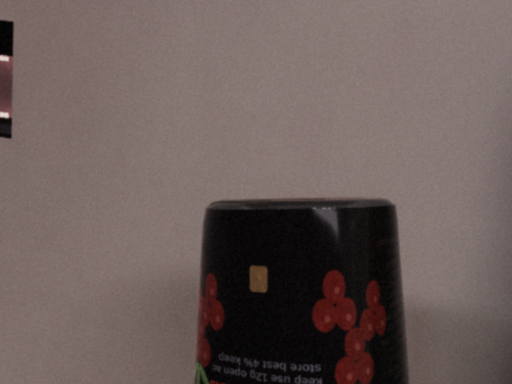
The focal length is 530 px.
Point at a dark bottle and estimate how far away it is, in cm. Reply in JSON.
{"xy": [329, 351], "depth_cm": 14.3}
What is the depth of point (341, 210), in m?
0.14
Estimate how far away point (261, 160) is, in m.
0.28
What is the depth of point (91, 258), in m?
0.30
